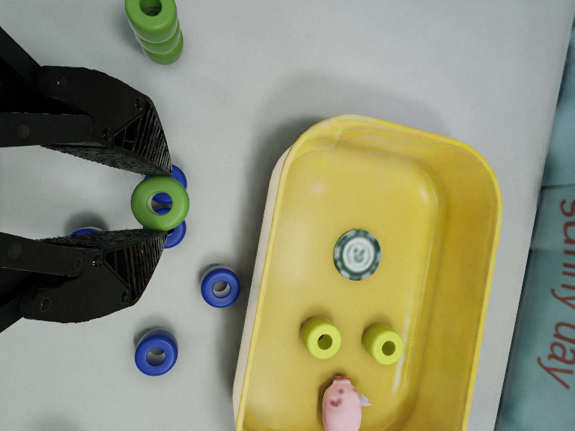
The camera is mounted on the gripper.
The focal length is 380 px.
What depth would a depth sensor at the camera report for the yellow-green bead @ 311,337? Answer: 27.9 centimetres
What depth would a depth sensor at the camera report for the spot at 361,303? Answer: 30.9 centimetres
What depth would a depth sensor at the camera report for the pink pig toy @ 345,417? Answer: 28.1 centimetres
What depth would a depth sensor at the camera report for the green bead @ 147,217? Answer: 18.4 centimetres
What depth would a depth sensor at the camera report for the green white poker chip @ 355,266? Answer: 30.4 centimetres
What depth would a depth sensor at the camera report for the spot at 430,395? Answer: 30.2 centimetres
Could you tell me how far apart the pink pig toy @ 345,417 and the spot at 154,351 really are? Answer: 14.7 centimetres
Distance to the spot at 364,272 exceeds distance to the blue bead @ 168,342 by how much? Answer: 5.0 centimetres
